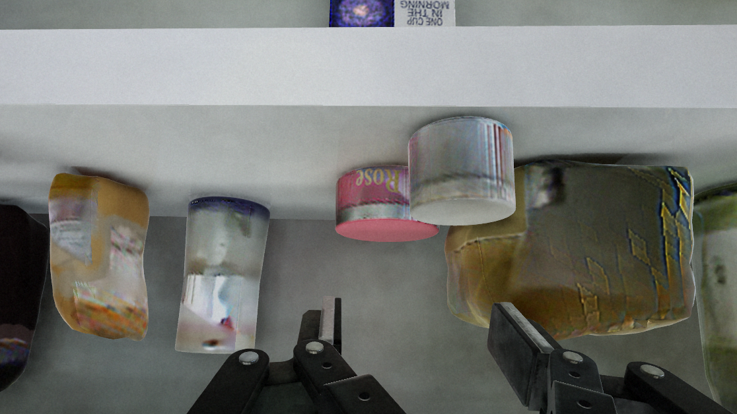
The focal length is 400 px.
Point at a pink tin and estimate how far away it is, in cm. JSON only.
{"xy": [349, 186], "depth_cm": 23.9}
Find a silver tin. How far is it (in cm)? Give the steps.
Location: (454, 142)
Edges: (408, 157), (512, 149)
Apparent size = sqrt((512 - 408)^2 + (157 - 149)^2) = 104 px
Physical size ≈ 4.6 cm
Depth = focal length * physical size / apparent size = 400 * 4.6 / 104 = 17.7 cm
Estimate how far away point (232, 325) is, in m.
0.289
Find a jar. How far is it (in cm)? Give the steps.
Location: (224, 326)
Edges: (216, 353), (230, 197)
Apparent size = sqrt((230 - 216)^2 + (353 - 197)^2) = 157 px
Physical size ≈ 11.3 cm
Depth = focal length * physical size / apparent size = 400 * 11.3 / 157 = 28.8 cm
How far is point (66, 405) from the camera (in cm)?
34.2
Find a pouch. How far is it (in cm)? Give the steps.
Location: (109, 237)
Edges: (97, 335), (99, 176)
Apparent size = sqrt((99 - 97)^2 + (335 - 176)^2) = 159 px
Physical size ≈ 9.7 cm
Depth = focal length * physical size / apparent size = 400 * 9.7 / 159 = 24.4 cm
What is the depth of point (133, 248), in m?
0.271
